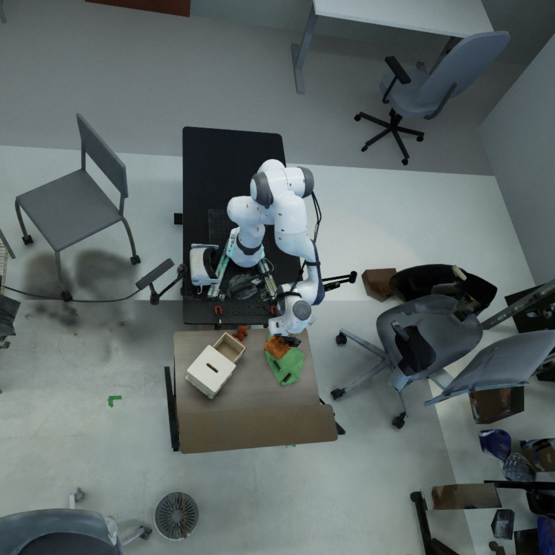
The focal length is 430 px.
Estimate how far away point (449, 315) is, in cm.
242.4
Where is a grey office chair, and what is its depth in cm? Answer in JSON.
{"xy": [427, 335], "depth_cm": 235.8}
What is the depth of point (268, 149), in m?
2.482
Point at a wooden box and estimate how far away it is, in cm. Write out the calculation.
Pixel: (219, 367)
Edge pixels: (196, 387), (236, 338)
Apparent size = √((236 - 196)² + (387 - 338)²) = 63 px
Real size ≈ 27.2 cm
Depth = focal length × real size / apparent size = 430 × 27.2 / 63 = 185.7 cm
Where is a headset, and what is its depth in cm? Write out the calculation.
Pixel: (200, 273)
Edge pixels: (203, 244), (205, 285)
Apparent size = √((205 - 203)² + (285 - 244)²) = 41 px
Real size ≈ 19.6 cm
Depth = focal length × real size / apparent size = 430 × 19.6 / 41 = 205.6 cm
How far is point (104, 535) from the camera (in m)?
1.531
